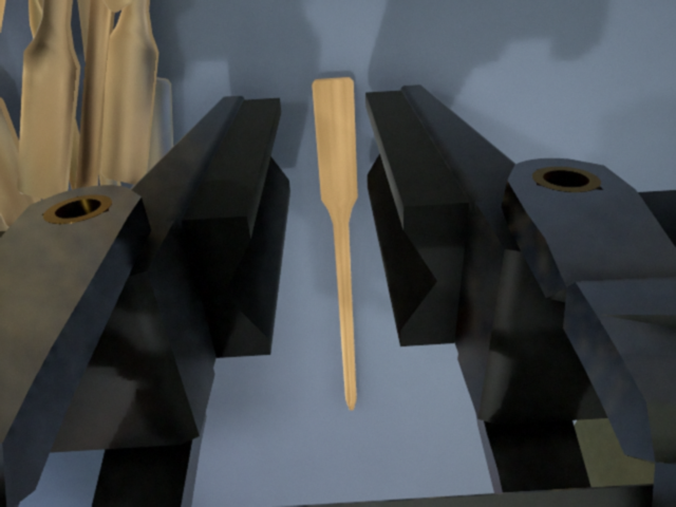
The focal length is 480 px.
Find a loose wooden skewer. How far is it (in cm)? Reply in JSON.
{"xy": [47, 117], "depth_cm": 9.5}
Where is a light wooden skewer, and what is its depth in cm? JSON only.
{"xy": [339, 188], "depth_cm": 11.6}
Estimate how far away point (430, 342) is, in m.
0.07
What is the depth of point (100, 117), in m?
0.10
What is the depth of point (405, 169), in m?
0.06
